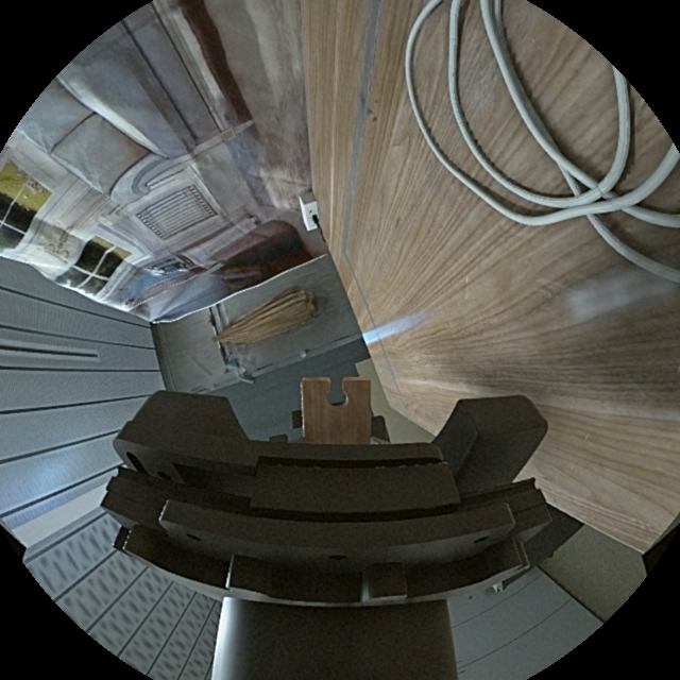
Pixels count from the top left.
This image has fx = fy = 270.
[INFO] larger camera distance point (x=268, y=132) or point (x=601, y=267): point (x=268, y=132)
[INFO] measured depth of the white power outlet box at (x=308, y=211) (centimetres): 79
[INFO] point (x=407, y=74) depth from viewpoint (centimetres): 13
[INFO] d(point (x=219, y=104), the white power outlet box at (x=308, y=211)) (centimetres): 48
